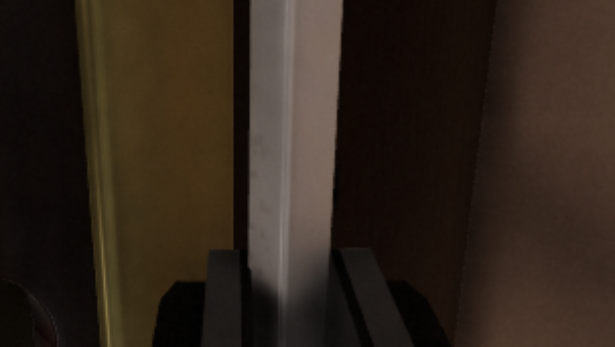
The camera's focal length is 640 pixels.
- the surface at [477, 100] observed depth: 0.228 metres
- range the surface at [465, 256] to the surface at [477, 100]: 0.067 metres
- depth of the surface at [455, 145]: 0.224 metres
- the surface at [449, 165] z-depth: 0.224 metres
